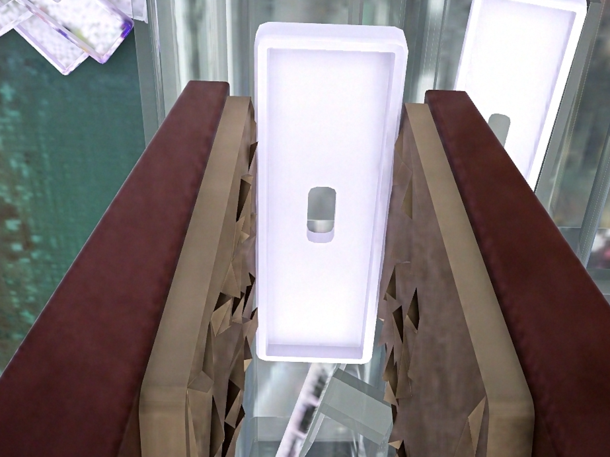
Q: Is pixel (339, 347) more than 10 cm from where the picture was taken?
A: No.
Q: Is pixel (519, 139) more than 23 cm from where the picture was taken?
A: No.
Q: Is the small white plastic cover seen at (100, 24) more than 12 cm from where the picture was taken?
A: Yes.
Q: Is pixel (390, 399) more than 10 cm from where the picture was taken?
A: No.
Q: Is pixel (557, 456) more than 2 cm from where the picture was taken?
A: Yes.
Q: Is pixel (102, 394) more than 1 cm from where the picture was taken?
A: Yes.
